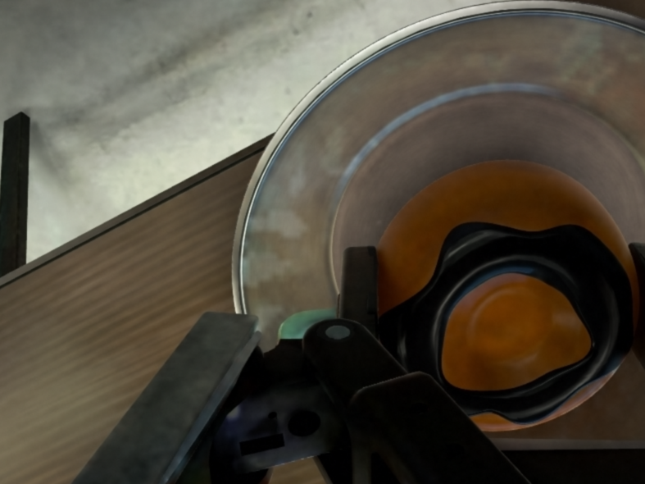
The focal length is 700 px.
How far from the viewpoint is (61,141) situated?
934 mm

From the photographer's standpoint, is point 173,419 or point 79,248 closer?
point 173,419

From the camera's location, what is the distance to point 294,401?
0.388 feet

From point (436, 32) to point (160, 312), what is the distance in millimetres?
115

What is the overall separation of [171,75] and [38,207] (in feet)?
0.895

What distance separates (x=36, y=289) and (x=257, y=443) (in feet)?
0.404

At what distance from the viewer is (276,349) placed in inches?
5.02

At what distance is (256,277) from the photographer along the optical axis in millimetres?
177

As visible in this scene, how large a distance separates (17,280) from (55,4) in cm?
75.8

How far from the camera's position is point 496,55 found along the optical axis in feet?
0.523

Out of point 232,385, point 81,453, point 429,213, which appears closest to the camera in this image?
point 232,385

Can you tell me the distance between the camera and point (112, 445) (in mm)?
90

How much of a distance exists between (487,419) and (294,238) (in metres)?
0.066

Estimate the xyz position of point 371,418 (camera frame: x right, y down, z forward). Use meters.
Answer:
(0.007, 0.024, 0.095)

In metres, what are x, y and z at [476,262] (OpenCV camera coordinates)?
(0.031, 0.004, 0.139)

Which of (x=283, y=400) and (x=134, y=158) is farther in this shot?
(x=134, y=158)

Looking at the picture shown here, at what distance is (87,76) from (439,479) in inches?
35.53

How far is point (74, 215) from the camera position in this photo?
0.975 meters

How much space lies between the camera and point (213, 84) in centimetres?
88.4

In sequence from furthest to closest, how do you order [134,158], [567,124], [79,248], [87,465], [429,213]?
[134,158] > [79,248] > [567,124] > [429,213] > [87,465]

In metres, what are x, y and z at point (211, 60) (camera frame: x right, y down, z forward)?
(-0.137, -0.225, 0.872)

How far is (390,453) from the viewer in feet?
0.297

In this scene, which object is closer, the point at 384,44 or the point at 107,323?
the point at 384,44
